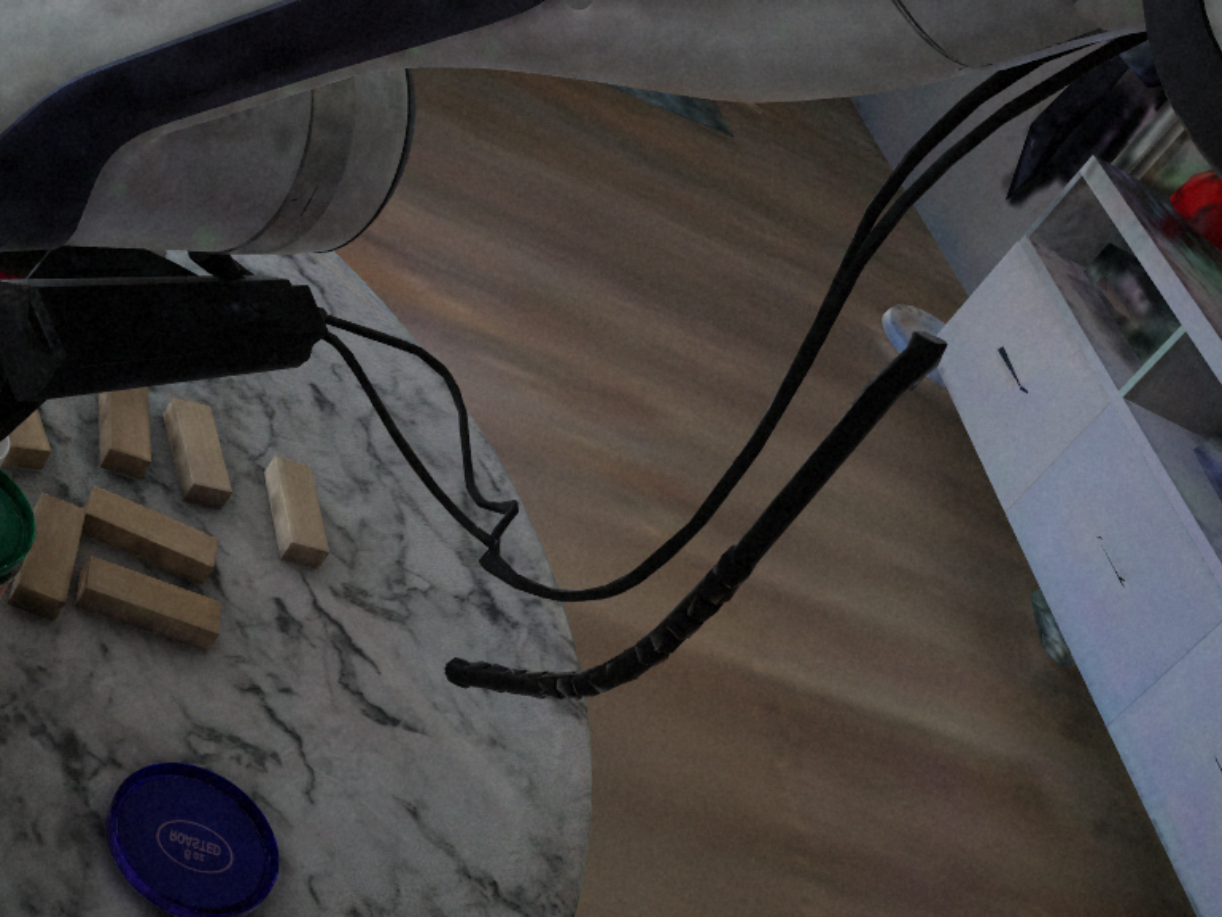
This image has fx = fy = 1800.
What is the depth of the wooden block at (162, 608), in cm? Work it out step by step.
Physical size ≈ 7.7 cm
Edge pixels: (79, 579), (219, 629)
Apparent size = √((219 - 79)² + (629 - 579)²) = 149 px
Depth = focal length × physical size / apparent size = 1800 × 7.7 / 149 = 93.0 cm
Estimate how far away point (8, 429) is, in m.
0.79
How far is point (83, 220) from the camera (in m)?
0.54
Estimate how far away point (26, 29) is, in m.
0.49
